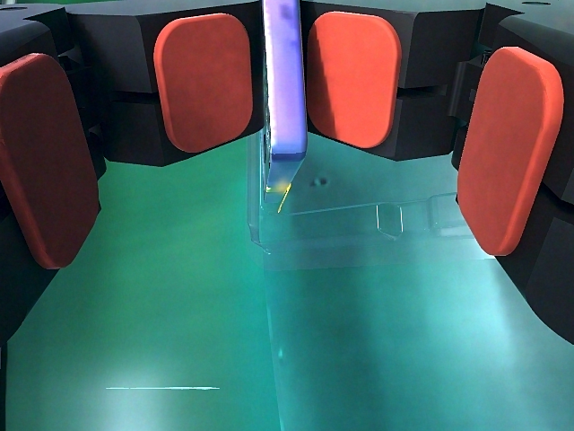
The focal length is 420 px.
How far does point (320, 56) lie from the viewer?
0.119 metres

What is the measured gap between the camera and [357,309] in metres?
0.230

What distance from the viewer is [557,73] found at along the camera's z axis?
2.39 inches

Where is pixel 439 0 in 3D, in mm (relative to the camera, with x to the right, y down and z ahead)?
(42, -60, 117)

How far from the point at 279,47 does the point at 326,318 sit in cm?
16.8

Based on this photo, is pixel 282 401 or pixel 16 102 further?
pixel 282 401

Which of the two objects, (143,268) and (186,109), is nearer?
(186,109)

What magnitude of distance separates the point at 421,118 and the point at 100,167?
87mm

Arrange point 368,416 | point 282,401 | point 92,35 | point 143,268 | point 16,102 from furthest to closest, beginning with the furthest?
point 143,268 > point 282,401 > point 368,416 > point 92,35 > point 16,102

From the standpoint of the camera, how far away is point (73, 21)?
100mm

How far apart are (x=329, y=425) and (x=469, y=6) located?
0.204 m

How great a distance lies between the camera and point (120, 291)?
0.330m

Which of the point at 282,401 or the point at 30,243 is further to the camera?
the point at 282,401

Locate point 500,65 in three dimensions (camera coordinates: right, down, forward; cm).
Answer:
(3.7, -2.6, 7.4)

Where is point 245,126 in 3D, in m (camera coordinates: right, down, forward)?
(-0.013, -0.027, 0.129)

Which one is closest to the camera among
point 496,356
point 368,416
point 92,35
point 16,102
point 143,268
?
point 16,102

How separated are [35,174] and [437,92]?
0.312 ft

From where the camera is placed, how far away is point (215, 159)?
12.11 inches

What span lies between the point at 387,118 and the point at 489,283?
128 mm

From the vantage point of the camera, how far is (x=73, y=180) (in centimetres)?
8.0

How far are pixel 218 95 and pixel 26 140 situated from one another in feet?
0.199

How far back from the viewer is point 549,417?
18.1 centimetres

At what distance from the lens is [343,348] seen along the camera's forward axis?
23.0 centimetres
